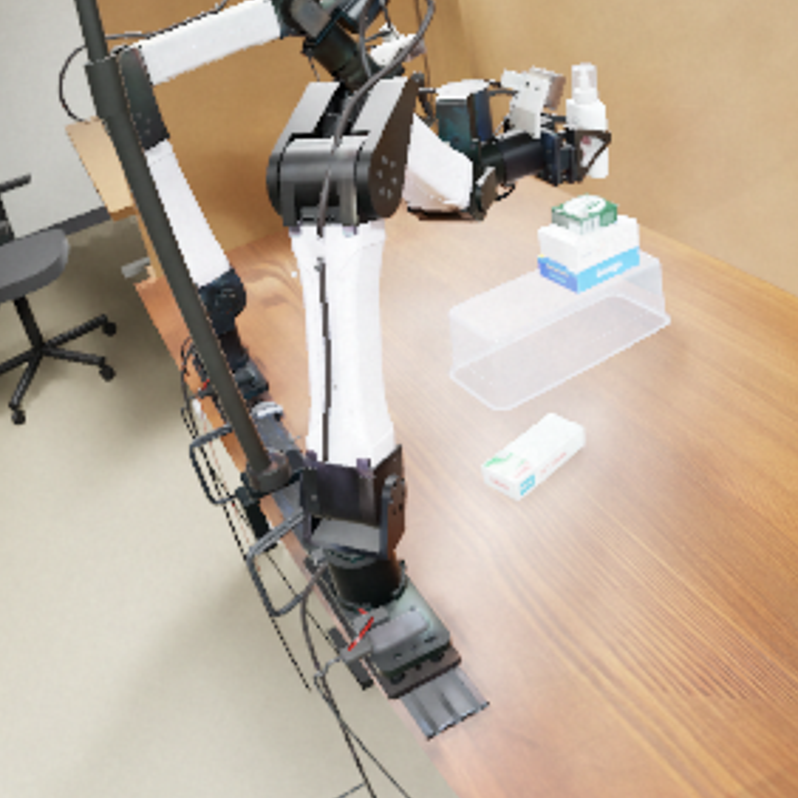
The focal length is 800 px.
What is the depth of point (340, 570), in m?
0.666
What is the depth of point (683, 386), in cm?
99.5
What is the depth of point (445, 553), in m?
0.806
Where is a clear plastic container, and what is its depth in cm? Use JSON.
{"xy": [519, 360], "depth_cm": 98.7}
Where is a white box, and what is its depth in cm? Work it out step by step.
Pixel: (536, 448)
Opposite edges: (492, 488), (577, 424)
Apparent size = √((577 − 492)² + (488 − 424)²) = 106 px
Physical size ≈ 12.5 cm
Depth = focal length × physical size / apparent size = 800 × 12.5 / 106 = 94.3 cm
